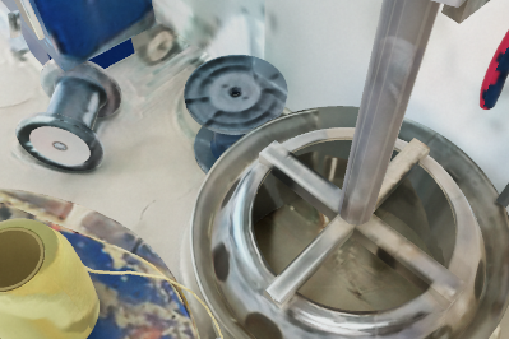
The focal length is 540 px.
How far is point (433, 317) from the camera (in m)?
0.943
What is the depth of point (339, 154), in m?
1.311
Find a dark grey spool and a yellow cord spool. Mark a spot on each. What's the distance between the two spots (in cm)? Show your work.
Dark grey spool: at (96, 89), depth ≈ 147.6 cm
Yellow cord spool: at (26, 274), depth ≈ 40.8 cm
Difference across the image ≈ 48.0 cm
Depth difference = 147.6 - 40.8 = 106.8 cm
Total distance = √(difference across the image² + depth difference²) = √(48.0² + 106.8²) = 117.1 cm
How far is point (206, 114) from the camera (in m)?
1.309
